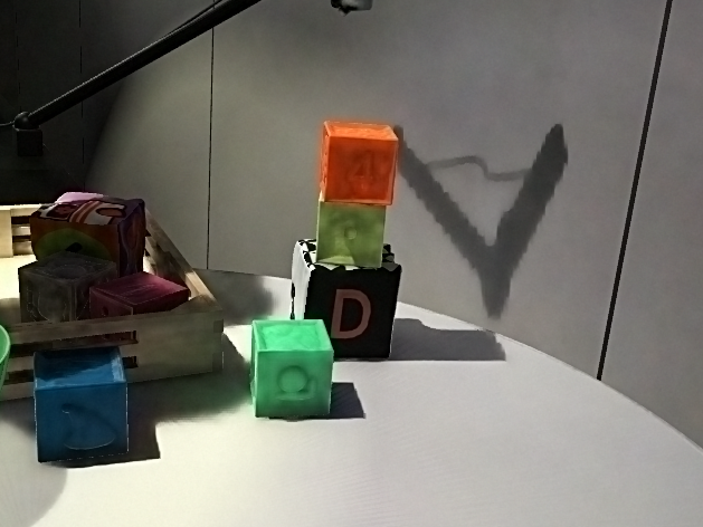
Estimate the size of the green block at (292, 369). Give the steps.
Actual span ≈ 7.4 cm
Endpoints: (292, 319), (292, 416)
Apparent span = 416 - 319 = 97 px
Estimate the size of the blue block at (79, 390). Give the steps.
Actual span ≈ 7.4 cm
Endpoints: (76, 348), (84, 457)
Apparent span = √((84 - 76)² + (457 - 348)²) = 109 px
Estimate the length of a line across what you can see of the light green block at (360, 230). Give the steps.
Actual span ≈ 5.3 cm
Endpoints: (317, 227), (384, 232)
Apparent span = √((384 - 317)² + (232 - 227)²) = 67 px
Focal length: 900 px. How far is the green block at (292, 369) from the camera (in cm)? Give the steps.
Distance from the camera = focal length · actual span / apparent span = 900 · 7.4 / 97 = 68.7 cm
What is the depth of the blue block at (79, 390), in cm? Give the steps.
Distance from the camera = focal length · actual span / apparent span = 900 · 7.4 / 109 = 61.1 cm
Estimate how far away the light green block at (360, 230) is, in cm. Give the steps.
Distance from the camera = focal length · actual span / apparent span = 900 · 5.3 / 67 = 71.2 cm
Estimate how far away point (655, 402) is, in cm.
111.9
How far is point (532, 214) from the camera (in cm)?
128.8
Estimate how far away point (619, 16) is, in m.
1.11
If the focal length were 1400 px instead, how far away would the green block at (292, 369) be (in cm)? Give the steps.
Distance from the camera = focal length · actual span / apparent span = 1400 · 7.4 / 97 = 106.8 cm
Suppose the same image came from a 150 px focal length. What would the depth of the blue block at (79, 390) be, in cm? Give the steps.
Distance from the camera = focal length · actual span / apparent span = 150 · 7.4 / 109 = 10.2 cm
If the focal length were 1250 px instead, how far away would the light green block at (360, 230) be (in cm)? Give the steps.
Distance from the camera = focal length · actual span / apparent span = 1250 · 5.3 / 67 = 98.9 cm
